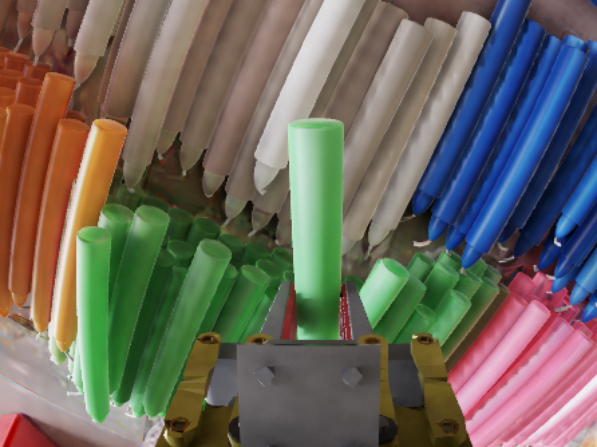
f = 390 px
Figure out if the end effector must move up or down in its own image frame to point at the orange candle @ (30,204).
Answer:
Move up in the image.
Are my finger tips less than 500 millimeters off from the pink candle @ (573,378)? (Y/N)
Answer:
Y.
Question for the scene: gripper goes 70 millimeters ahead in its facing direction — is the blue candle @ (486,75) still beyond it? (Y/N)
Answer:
Y.
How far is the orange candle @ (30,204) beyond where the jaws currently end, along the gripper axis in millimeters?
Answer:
44 millimeters.
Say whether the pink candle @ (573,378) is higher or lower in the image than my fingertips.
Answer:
In the image, the pink candle @ (573,378) appears lower than the fingertips.
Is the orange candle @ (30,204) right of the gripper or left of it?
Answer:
For the orange candle @ (30,204), it's left.
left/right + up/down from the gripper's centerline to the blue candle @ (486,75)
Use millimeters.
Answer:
121 millimeters to the right and 130 millimeters up in the gripper frame.
